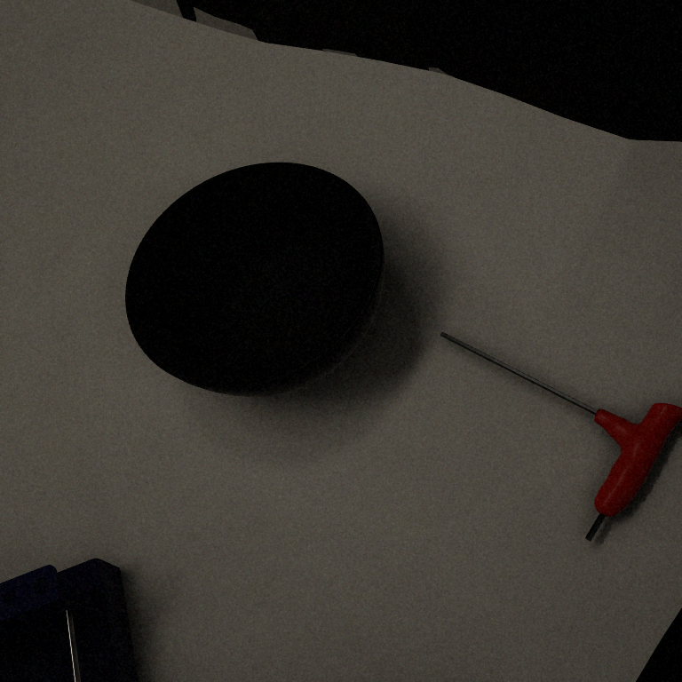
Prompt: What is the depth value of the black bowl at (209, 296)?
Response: Relative to the camera, the black bowl at (209, 296) sits at a depth of 66.7 centimetres.

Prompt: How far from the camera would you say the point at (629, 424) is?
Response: The picture puts the point at (629, 424) at a depth of 54.2 centimetres.

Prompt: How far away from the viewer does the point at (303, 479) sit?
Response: The range from the camera to the point at (303, 479) is 60.3 centimetres.

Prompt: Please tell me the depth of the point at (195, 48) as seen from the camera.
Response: The depth of the point at (195, 48) is 77.3 centimetres.

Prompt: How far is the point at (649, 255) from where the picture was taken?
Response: Along the camera's viewing axis, the point at (649, 255) is 58.2 centimetres out.

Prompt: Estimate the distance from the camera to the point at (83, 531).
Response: The distance from the camera to the point at (83, 531) is 63.3 centimetres.

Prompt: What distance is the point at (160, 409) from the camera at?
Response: In camera coordinates, the point at (160, 409) has a depth of 65.7 centimetres.

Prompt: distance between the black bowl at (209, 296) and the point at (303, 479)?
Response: The distance from the black bowl at (209, 296) to the point at (303, 479) is 15.2 centimetres.

